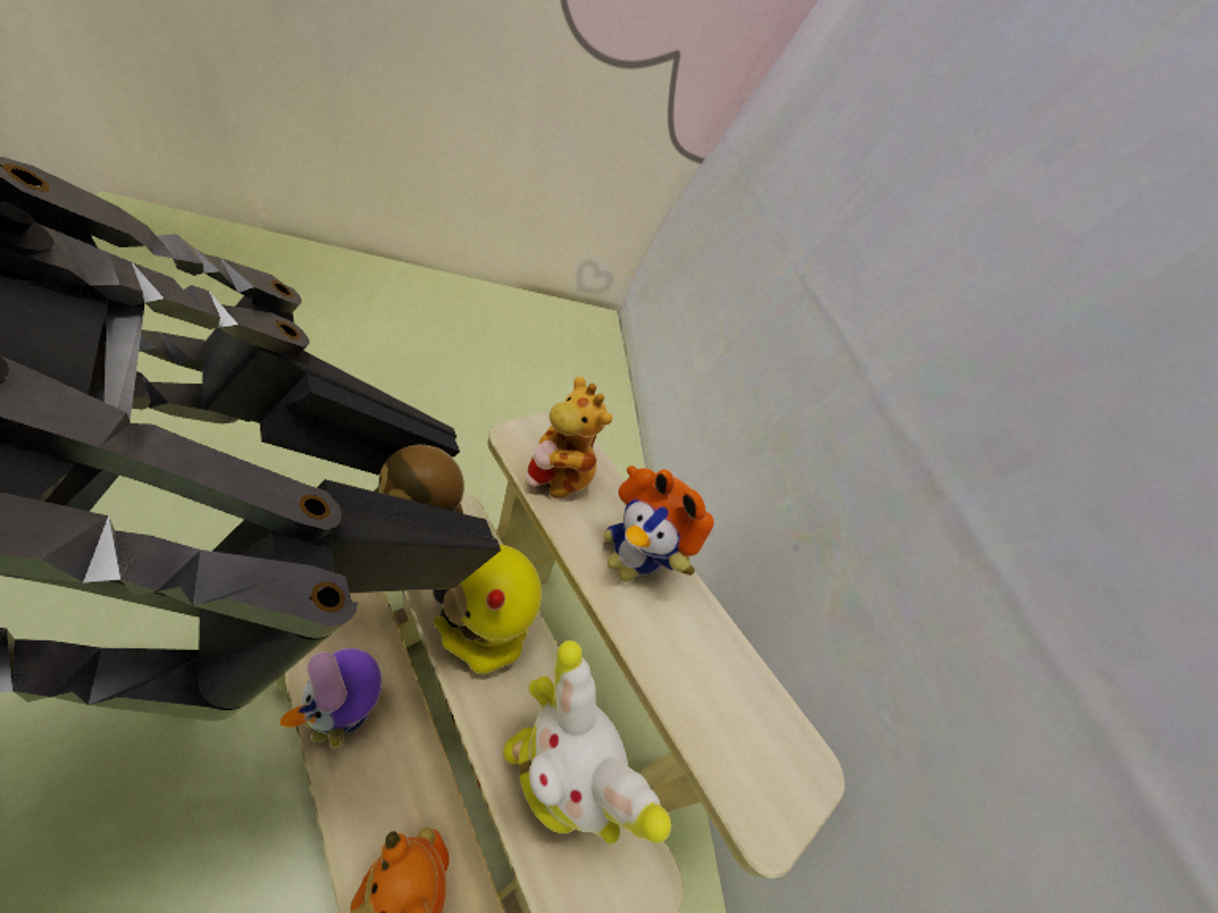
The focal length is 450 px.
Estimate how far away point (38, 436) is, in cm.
6.1
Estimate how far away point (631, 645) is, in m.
0.17
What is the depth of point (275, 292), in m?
0.12
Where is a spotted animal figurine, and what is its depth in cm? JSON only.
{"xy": [565, 439], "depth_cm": 19.2}
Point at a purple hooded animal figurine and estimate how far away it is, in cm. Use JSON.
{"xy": [333, 698], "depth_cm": 16.4}
